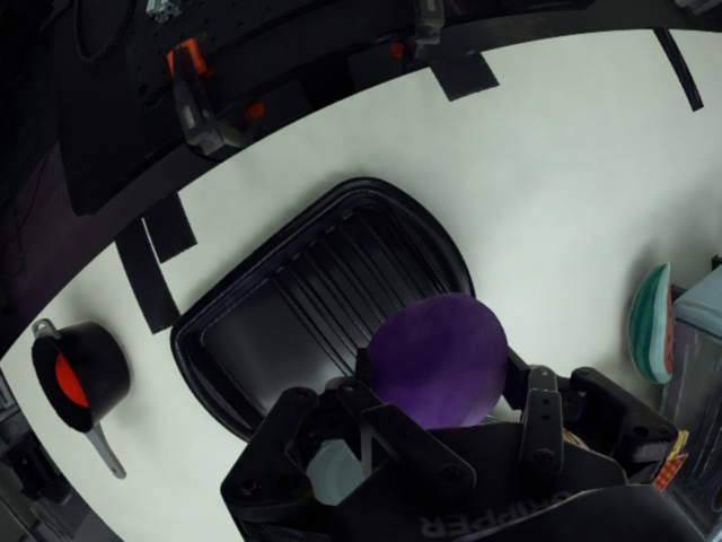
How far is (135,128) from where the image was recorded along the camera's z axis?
0.695ft

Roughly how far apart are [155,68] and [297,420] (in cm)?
29.0

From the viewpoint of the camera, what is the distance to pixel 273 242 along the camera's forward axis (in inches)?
8.25

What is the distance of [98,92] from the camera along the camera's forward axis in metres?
0.203

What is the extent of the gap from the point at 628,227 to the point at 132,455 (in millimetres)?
675

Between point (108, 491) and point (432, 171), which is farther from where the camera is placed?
point (108, 491)

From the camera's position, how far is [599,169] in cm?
21.5

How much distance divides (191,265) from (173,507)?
41.3cm

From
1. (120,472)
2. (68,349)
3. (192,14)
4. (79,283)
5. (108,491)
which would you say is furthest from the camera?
(108,491)

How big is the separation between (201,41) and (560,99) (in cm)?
31.0

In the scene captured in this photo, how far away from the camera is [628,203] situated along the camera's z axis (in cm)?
21.8

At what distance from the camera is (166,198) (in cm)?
24.0

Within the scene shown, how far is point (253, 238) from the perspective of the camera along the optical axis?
243mm

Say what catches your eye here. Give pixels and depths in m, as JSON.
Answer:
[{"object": "green striped watermelon toy", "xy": [651, 313], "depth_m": 0.193}, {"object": "black pot", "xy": [100, 352], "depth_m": 0.236}]

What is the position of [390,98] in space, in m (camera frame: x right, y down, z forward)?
(0.023, -0.134, 0.217)

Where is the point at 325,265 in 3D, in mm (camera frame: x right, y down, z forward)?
(-28, -4, 242)

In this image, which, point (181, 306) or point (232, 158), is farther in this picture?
point (181, 306)

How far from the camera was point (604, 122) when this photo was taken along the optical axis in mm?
206
